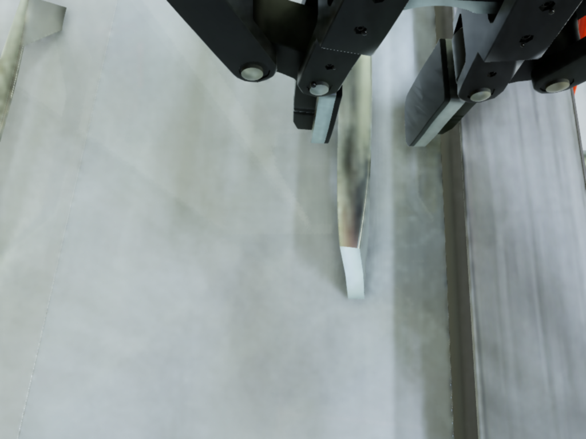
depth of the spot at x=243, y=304 188 mm
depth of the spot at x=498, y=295 138 mm
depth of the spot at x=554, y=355 129 mm
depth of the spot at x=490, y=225 145 mm
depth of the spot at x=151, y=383 187 mm
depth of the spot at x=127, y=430 183 mm
